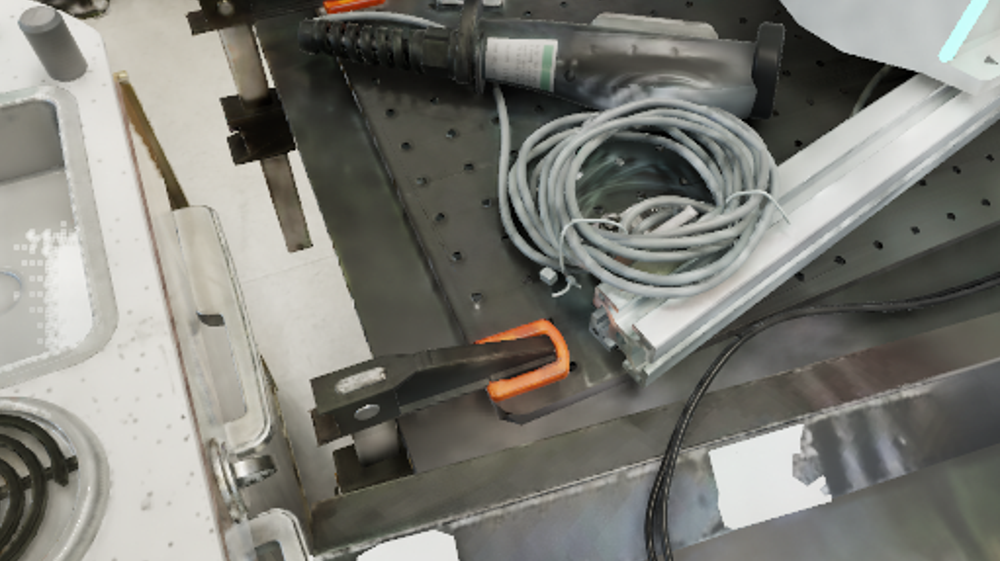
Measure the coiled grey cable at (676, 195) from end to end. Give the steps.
Physical size ≈ 12.1 cm
Edges: (526, 228), (778, 173)
Size in pixels = sqrt((778 - 526)^2 + (228 - 173)^2) = 258 px
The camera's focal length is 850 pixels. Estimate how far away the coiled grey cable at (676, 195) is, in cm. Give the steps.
Depth = focal length * physical size / size in pixels = 850 * 12.1 / 258 = 39.9 cm
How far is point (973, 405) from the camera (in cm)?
39.5
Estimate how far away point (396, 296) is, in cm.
40.5
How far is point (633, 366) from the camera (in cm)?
37.5
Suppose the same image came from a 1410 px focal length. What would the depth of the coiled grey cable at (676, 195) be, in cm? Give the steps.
Depth = focal length * physical size / size in pixels = 1410 * 12.1 / 258 = 66.1 cm
